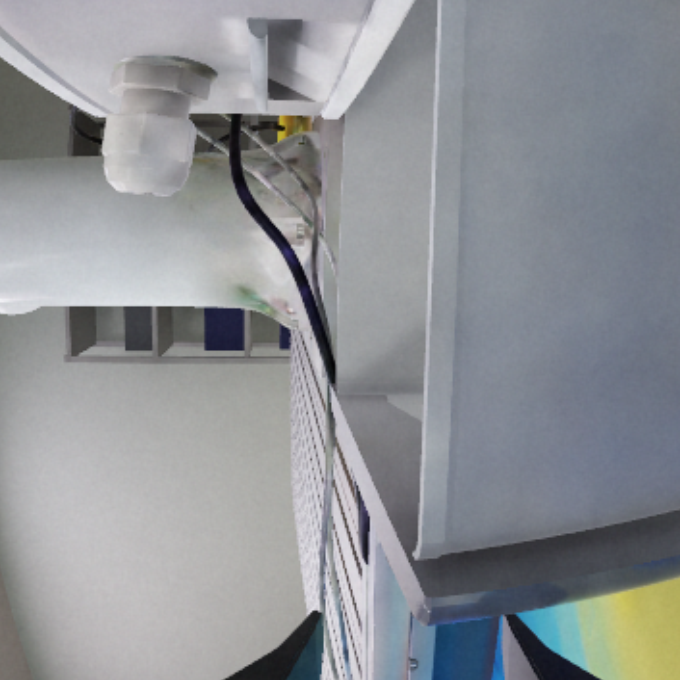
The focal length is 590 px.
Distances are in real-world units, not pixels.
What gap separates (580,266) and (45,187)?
451 millimetres

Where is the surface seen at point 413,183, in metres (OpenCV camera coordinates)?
(0.030, -0.065, 0.240)

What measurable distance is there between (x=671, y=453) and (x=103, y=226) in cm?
42.6

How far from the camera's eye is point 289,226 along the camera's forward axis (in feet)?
1.47

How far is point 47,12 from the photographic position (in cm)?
10.9

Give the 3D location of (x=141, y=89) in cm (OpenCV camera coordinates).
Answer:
(-5.7, -6.9, 15.1)

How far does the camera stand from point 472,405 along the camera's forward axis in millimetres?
108

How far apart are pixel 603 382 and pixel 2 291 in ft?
1.61

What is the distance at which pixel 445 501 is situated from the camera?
0.357ft

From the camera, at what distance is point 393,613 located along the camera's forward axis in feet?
0.95

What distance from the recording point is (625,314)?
0.365ft

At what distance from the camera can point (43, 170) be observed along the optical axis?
17.61 inches

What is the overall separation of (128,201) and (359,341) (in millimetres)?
280

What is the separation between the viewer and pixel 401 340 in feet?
0.82

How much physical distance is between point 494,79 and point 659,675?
0.617ft

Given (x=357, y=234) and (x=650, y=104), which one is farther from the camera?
(x=357, y=234)

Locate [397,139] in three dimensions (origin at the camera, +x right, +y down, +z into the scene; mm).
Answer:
(23, -83, 237)

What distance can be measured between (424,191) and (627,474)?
157 millimetres

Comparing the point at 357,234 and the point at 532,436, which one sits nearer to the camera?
the point at 532,436

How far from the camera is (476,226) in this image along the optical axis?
4.05 inches
